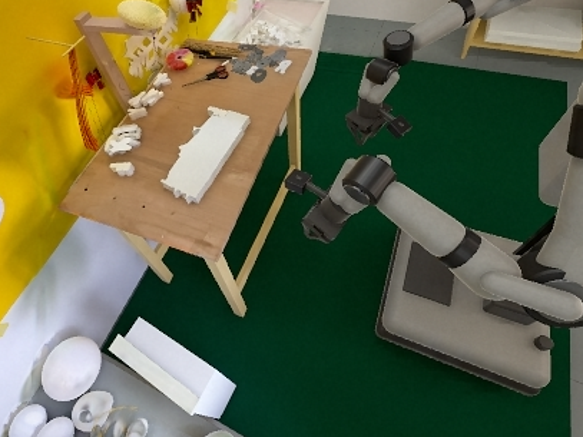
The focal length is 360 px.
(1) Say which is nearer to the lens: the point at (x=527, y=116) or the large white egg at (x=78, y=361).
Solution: The large white egg at (x=78, y=361)
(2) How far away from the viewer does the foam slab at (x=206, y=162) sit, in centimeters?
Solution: Approx. 93.6cm
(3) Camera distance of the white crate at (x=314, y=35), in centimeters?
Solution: Approx. 185.7cm
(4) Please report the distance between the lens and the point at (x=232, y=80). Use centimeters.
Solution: Approx. 113.9cm
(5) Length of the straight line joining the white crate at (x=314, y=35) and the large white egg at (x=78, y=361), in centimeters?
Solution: Approx. 181.0cm
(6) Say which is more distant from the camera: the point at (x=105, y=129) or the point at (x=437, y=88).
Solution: The point at (x=437, y=88)
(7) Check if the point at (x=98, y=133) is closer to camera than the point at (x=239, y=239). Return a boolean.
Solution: True
